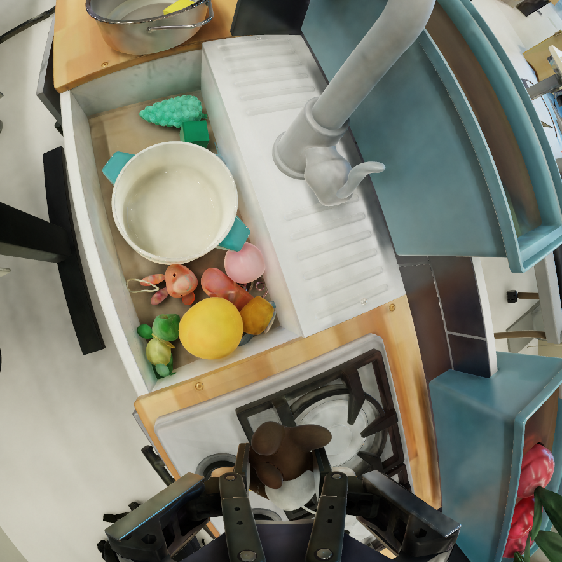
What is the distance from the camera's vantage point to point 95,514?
66.9 cm

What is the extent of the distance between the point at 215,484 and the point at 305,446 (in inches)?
2.17

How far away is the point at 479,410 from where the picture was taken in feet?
0.55

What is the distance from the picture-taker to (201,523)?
0.11 m

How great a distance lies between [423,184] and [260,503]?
0.30 m

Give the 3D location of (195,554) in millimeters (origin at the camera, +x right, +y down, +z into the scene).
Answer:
(-30, 96, 73)

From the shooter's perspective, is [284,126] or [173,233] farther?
[173,233]

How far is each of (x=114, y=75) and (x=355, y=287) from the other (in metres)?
0.34

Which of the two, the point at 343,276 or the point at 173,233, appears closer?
the point at 343,276

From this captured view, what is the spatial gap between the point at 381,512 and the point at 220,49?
1.305 feet

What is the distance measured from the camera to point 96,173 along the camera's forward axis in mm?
285

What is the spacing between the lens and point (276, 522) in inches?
3.71

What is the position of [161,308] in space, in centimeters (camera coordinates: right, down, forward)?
(-13.0, 2.9, 31.2)

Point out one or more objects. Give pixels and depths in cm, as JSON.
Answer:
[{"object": "shiny red round food", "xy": [540, 468], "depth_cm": 13.9}, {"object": "grey faucet", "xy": [405, 7], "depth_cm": 8.2}, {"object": "green toy grapes", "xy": [189, 107], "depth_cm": 29.8}, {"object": "teal planter box", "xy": [473, 498], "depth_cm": 18.3}]

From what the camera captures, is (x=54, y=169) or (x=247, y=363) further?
(x=54, y=169)

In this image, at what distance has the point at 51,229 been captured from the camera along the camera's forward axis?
0.57m

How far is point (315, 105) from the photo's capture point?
0.18 m

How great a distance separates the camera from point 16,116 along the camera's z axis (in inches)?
25.04
